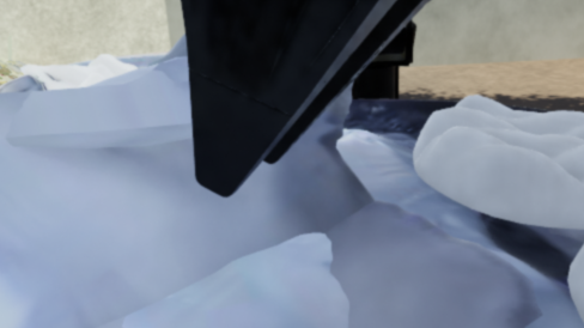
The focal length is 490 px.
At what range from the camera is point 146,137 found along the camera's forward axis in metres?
0.206

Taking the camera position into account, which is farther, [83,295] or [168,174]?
[168,174]

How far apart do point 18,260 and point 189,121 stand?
82 millimetres

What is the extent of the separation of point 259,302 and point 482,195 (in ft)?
0.420

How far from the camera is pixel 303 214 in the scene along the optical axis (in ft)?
0.758

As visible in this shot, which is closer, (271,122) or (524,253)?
(271,122)

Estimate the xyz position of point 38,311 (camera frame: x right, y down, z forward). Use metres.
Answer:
(-0.085, 0.049, 0.171)

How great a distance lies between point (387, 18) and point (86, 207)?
13.3cm

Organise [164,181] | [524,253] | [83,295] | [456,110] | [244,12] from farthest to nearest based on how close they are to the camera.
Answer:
[456,110]
[524,253]
[164,181]
[83,295]
[244,12]

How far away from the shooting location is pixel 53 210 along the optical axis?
0.185 meters

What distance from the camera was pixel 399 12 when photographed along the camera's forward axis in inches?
5.51

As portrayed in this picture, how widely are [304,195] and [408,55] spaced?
1.159ft

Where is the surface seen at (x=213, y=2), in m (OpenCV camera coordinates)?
(-0.017, -0.036, 0.105)

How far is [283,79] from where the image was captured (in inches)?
4.15

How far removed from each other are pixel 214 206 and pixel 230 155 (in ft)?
0.327

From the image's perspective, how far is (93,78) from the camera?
2.578 ft

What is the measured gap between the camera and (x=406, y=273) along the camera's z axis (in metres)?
0.188

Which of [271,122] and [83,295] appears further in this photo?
[83,295]

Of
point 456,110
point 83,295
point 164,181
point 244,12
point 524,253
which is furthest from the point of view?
point 456,110

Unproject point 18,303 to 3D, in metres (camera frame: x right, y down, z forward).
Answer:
(-0.091, 0.045, 0.168)

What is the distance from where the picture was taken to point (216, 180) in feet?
0.432

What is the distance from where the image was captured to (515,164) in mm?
238

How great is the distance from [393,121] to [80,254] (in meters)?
0.279
